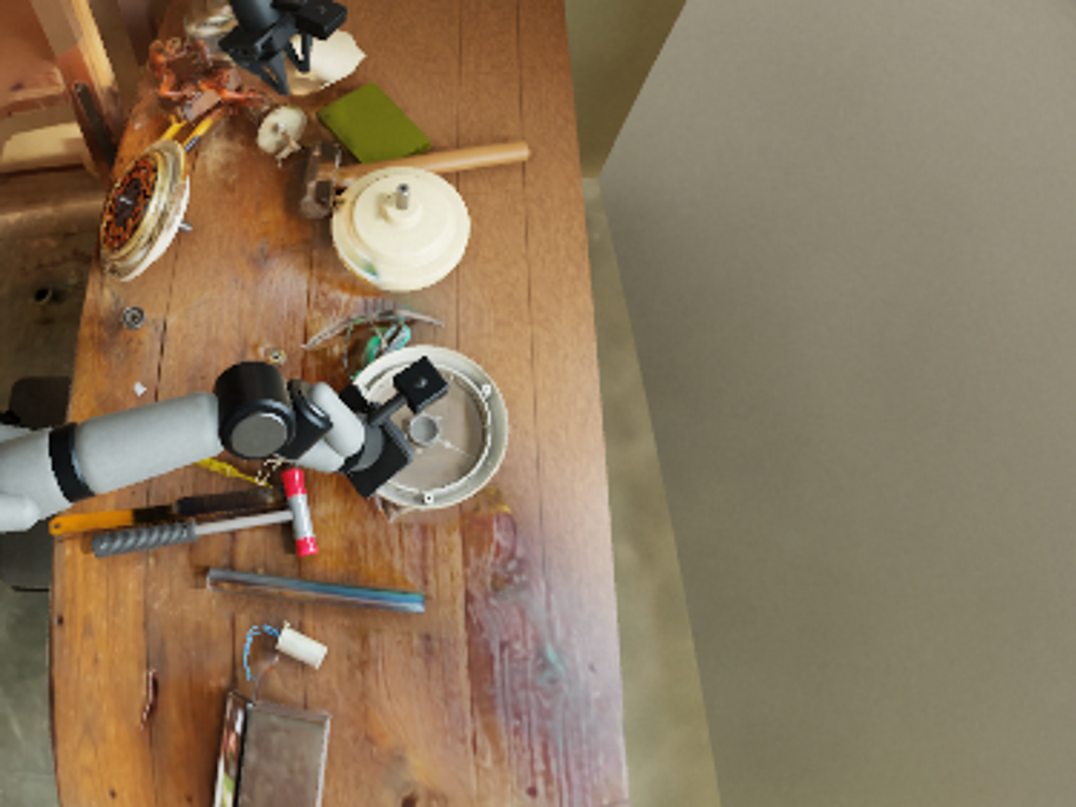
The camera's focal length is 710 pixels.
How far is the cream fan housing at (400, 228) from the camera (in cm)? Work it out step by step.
True size ~ 17.5 cm
Opposite edges: (332, 228), (467, 228)
Size in the image = 467 - 332 = 135 px
Distance from the camera = focal length * true size / size in the image = 710 * 17.5 / 135 = 92.0 cm
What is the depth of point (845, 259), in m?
2.188
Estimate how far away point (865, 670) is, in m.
1.797
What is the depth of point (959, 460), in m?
2.082
